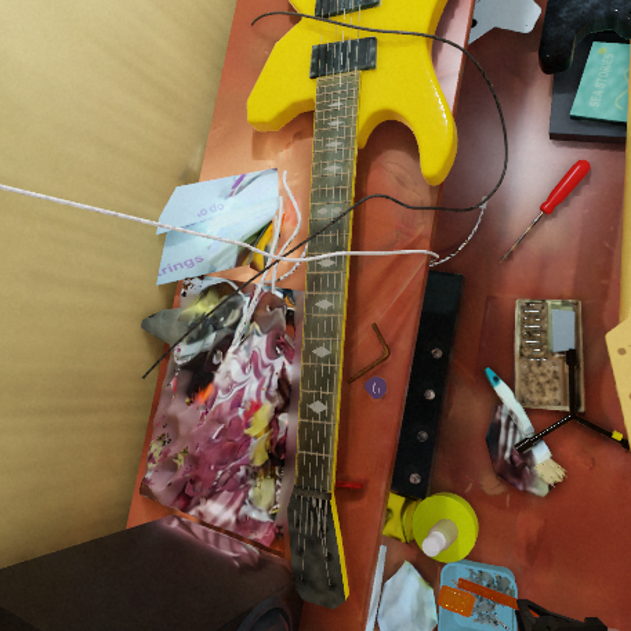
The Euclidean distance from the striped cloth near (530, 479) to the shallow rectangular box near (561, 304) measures 25 cm.
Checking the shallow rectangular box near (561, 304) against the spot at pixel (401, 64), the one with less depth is the spot at pixel (401, 64).
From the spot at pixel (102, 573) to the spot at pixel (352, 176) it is 49 cm.
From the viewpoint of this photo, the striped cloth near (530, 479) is 87 cm away.
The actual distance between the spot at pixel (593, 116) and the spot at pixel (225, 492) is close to 72 cm.
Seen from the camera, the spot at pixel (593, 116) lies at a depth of 84 cm.
